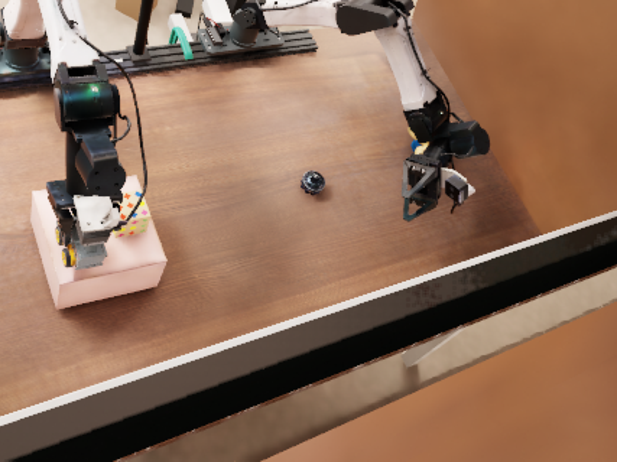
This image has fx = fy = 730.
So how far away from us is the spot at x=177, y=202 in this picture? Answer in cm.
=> 145
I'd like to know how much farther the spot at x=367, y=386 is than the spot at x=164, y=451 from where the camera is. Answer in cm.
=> 30
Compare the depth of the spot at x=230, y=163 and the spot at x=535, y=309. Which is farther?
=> spot at x=535, y=309
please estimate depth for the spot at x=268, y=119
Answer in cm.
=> 163
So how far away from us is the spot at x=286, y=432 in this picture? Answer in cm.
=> 207
